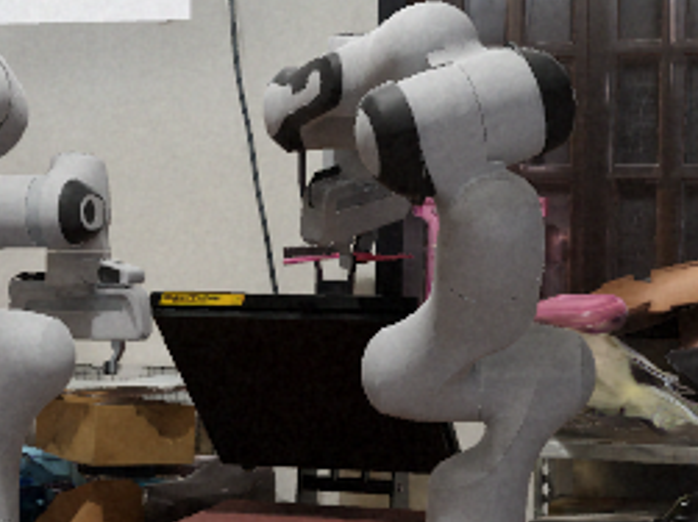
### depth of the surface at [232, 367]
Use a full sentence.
The depth of the surface at [232, 367] is 2.41 m.

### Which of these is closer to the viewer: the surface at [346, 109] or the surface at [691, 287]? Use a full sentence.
Between the surface at [691, 287] and the surface at [346, 109], the nearer to the camera turns out to be the surface at [346, 109].

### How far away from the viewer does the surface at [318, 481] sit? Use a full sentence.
The surface at [318, 481] appears at a camera distance of 2.62 m.

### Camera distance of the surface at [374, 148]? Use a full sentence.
Along the camera's viewing axis, the surface at [374, 148] is 1.62 m out.

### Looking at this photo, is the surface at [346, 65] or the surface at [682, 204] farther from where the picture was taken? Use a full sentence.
Of the surface at [346, 65] and the surface at [682, 204], the one sitting further away is the surface at [682, 204].

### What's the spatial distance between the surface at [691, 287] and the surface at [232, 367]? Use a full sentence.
The distance from the surface at [691, 287] to the surface at [232, 367] is 0.69 m.

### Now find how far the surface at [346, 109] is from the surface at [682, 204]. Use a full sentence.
Between the surface at [682, 204] and the surface at [346, 109], the distance is 1.06 m.

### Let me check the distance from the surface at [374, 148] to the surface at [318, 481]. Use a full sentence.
The surface at [374, 148] and the surface at [318, 481] sit about 1.10 m from each other.

